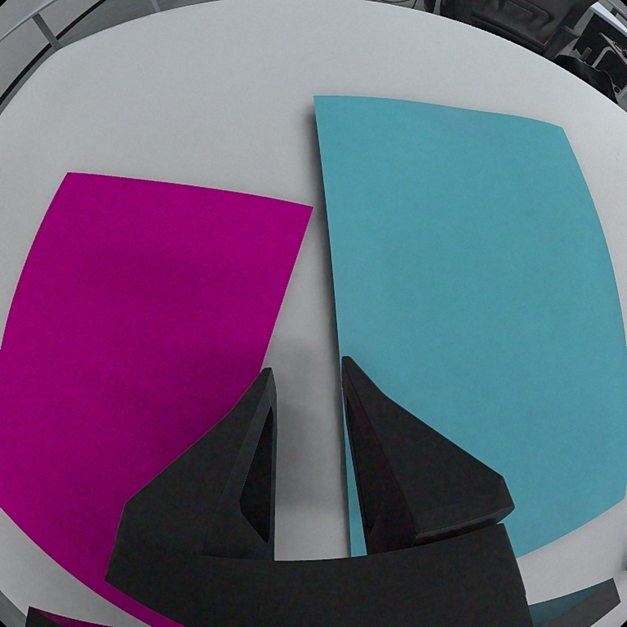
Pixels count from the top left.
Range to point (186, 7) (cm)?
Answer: Around 23.6 cm.
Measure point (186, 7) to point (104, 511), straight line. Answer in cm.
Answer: approx 55.8 cm
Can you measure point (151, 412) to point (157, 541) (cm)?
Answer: The distance is about 12.0 cm.
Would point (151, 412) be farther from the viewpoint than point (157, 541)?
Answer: yep
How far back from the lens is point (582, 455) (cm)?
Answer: Depth: 12.2 cm.
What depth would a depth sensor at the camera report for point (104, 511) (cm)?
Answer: Somewhere near 12.6 cm.
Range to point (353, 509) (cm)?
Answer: 12.4 cm from the camera.
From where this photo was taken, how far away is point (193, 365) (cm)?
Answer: Close to 14.3 cm.
